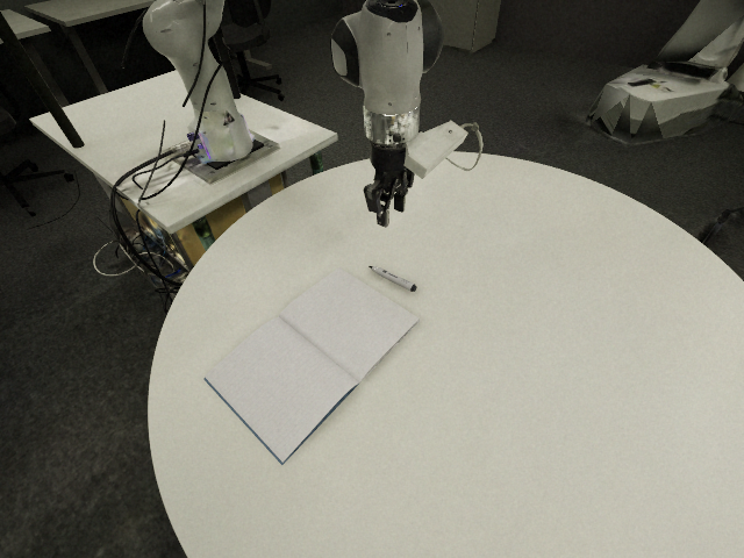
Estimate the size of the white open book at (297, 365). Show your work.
True span ≈ 35.1 cm
Edge pixels: (241, 421), (374, 289)
Span in pixels = √((374 − 241)² + (421 − 289)²) = 187 px
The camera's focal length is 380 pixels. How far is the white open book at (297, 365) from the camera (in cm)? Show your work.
Distance = focal length × true span / span in pixels = 380 × 35.1 / 187 = 71.3 cm
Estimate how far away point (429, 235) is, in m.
0.932
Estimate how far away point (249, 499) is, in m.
0.560
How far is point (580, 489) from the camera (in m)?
0.550
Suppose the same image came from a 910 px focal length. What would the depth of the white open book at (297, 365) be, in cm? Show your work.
Distance = focal length × true span / span in pixels = 910 × 35.1 / 187 = 170.8 cm
